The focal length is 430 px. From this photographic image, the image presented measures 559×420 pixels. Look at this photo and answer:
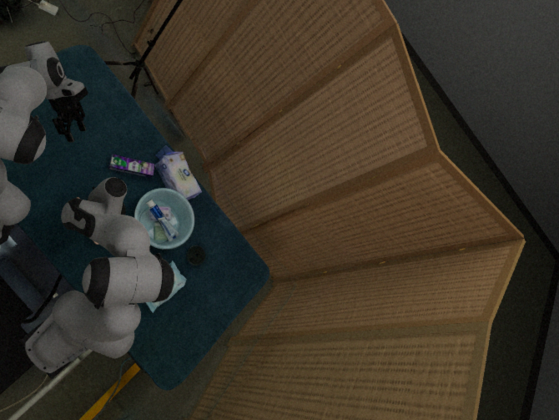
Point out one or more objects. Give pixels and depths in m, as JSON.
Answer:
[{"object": "purple toothpaste box", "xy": [148, 170], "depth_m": 1.843}, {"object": "light purple tissue pack", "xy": [176, 166], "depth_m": 1.877}]

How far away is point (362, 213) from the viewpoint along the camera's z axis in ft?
6.47

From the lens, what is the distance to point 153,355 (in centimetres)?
171.3

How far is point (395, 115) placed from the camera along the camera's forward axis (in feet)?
5.38

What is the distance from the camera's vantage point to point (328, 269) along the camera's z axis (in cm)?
255.0

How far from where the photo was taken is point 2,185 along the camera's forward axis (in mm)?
1066

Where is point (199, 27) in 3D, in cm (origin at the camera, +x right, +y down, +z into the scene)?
(-44.5, -102.0, 230.1)

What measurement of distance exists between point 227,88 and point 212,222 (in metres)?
0.84

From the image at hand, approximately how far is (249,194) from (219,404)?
1.11m

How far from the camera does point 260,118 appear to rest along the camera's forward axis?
232.2 cm

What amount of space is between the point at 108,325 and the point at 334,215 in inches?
49.29

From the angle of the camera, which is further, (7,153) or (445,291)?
(445,291)

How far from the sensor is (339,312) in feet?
6.83

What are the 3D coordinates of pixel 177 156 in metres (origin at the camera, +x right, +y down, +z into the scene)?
(-0.456, -0.239, 1.888)

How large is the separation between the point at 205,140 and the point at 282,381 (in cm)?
151.2

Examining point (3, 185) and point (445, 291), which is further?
point (445, 291)

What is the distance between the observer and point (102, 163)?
177.4cm

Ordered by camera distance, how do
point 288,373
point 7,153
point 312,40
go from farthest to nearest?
point 288,373, point 312,40, point 7,153
